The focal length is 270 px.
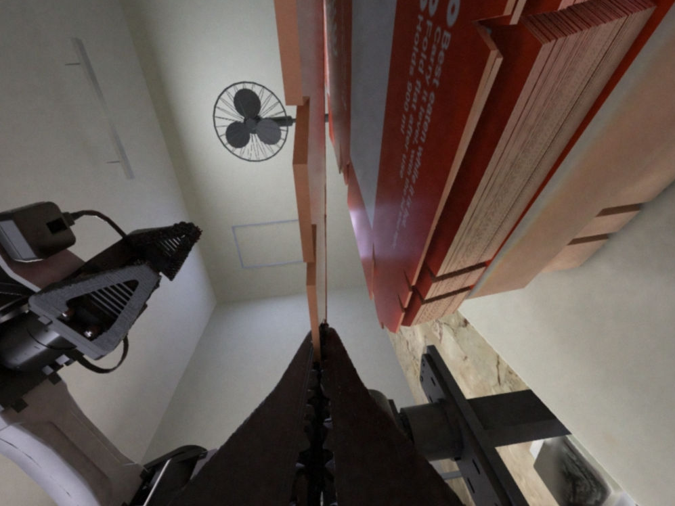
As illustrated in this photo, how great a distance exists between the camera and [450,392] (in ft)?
1.213

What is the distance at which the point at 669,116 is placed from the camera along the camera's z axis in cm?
8.2

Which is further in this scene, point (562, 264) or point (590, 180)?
point (562, 264)

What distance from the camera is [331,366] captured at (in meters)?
0.064

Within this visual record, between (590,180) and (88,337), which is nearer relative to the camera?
(590,180)

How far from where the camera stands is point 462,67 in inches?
2.60

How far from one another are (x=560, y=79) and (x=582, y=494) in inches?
60.87

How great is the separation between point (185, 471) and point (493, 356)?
63.26 inches

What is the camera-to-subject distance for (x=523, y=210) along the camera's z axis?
0.343 ft

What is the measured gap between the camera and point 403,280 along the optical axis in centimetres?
13.6

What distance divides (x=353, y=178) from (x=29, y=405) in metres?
0.408

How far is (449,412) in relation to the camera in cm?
34.6

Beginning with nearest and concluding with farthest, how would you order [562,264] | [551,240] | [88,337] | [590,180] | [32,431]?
[590,180] → [551,240] → [562,264] → [88,337] → [32,431]

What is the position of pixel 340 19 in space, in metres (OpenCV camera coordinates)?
(0.003, -0.197, 0.227)

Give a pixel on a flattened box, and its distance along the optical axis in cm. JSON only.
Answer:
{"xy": [306, 166], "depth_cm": 2.8}

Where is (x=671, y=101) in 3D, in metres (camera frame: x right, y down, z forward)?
(0.094, -0.043, 0.077)

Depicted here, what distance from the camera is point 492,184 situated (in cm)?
8.9

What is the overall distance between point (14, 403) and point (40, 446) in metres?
0.054
